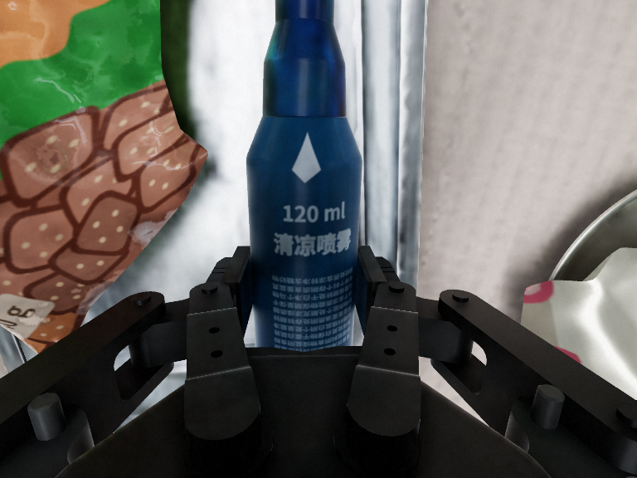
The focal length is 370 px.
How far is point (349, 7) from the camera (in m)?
0.14
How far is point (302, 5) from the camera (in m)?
0.11
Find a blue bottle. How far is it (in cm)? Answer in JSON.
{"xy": [308, 205], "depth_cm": 11.8}
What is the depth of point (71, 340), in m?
0.09
